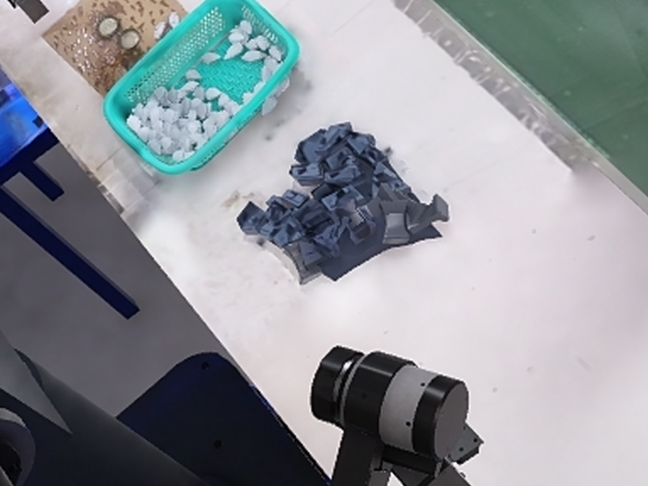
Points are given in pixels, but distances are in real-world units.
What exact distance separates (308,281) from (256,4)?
349 millimetres

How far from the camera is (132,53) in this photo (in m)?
1.893

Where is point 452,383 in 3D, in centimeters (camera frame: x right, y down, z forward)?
(9.1, 10.0, 108.2)

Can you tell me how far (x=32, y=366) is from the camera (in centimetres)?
163.8

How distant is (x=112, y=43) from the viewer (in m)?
1.911

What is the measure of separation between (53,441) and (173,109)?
0.494 m

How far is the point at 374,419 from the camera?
42.77 inches

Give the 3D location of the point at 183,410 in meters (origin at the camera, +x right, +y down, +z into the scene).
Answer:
(-0.201, 0.241, 2.217)

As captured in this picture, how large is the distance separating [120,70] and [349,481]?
3.004ft

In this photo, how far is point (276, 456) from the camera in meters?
2.138

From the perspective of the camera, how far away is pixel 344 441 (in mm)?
1105

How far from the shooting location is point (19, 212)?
2.284 m

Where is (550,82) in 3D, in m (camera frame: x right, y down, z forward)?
(0.253, -0.179, 1.690)

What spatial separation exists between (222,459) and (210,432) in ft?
0.152

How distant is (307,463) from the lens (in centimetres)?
211.8

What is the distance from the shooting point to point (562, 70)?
1.692 metres
